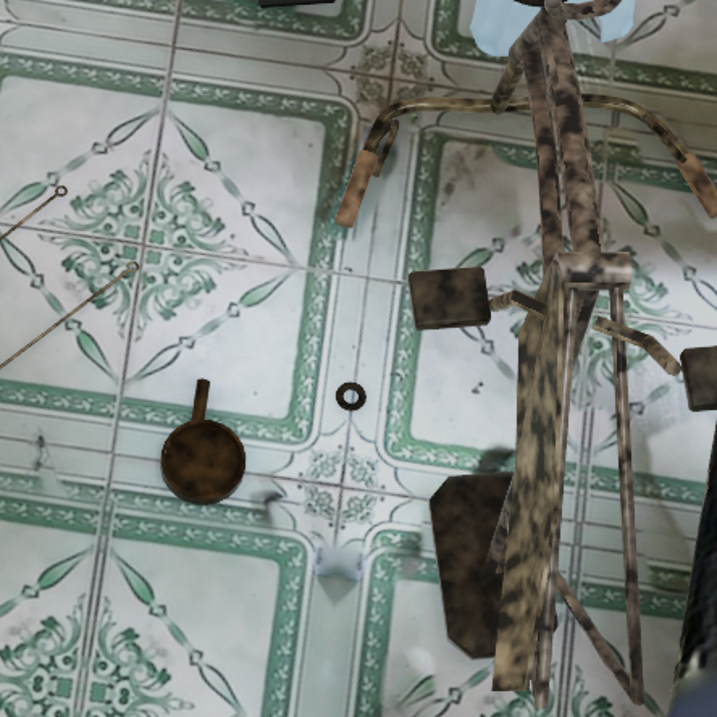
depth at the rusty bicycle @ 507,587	3.86 m.
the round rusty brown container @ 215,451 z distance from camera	4.37 m.
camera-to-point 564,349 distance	3.85 m.
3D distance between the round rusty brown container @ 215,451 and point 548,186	0.59 m.
